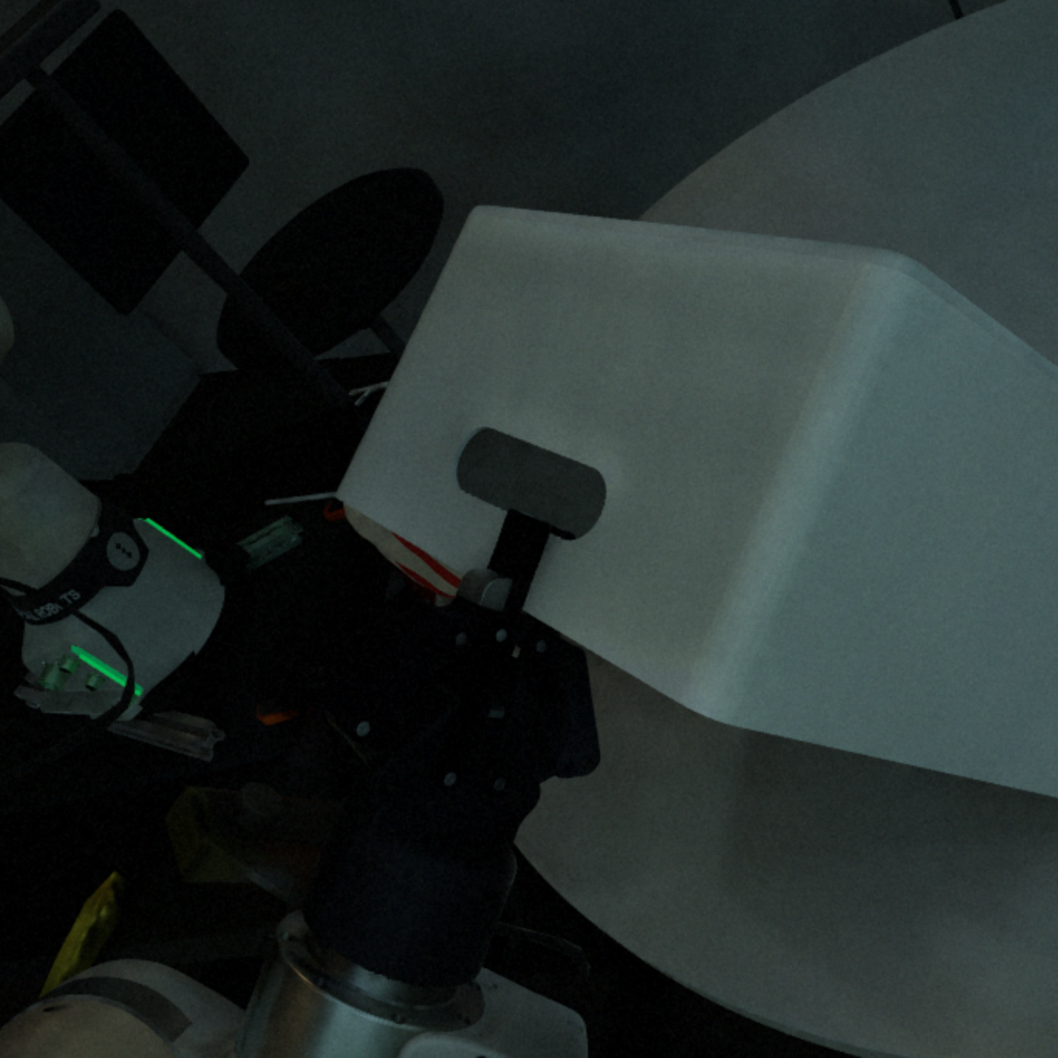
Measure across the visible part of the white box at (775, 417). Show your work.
True size ≈ 16.4 cm
Endpoints: (709, 717), (815, 241)
Apparent size = sqrt((815 - 709)^2 + (717 - 241)^2) = 488 px
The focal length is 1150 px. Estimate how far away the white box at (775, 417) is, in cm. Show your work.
Depth = focal length * true size / apparent size = 1150 * 16.4 / 488 = 38.6 cm
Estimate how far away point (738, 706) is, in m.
0.372
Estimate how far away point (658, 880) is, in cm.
73.4
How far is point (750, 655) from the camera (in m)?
0.371
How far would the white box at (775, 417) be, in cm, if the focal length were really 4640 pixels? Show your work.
Depth = focal length * true size / apparent size = 4640 * 16.4 / 488 = 155.9 cm
